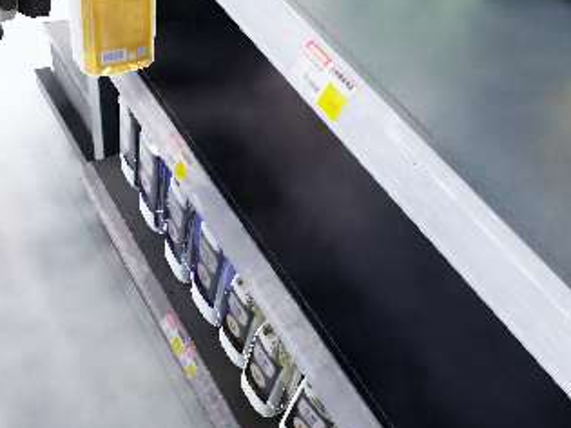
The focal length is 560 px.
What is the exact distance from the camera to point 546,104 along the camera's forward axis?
0.444 meters

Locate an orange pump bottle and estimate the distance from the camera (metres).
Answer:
(109, 20), 0.723 metres

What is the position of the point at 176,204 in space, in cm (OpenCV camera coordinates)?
(-15.6, -1.5, 84.1)

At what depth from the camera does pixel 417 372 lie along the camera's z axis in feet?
1.993

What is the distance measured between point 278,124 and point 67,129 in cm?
67.7

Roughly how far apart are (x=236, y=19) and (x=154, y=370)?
72.7cm

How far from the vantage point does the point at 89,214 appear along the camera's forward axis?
1.227 metres

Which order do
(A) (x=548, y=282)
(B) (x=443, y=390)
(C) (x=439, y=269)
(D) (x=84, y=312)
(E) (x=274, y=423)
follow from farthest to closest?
(D) (x=84, y=312)
(E) (x=274, y=423)
(C) (x=439, y=269)
(B) (x=443, y=390)
(A) (x=548, y=282)

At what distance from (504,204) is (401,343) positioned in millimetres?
307

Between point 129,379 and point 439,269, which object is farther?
point 129,379

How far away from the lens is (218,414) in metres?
0.855

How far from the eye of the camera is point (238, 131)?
79.7 cm

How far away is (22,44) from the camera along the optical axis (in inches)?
60.26

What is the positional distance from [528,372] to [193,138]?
51.1 cm

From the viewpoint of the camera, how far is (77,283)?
1.123 m

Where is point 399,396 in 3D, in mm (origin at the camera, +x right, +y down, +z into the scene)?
(120, 190, 587)

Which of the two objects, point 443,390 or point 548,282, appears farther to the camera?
point 443,390

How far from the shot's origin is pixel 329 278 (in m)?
0.666
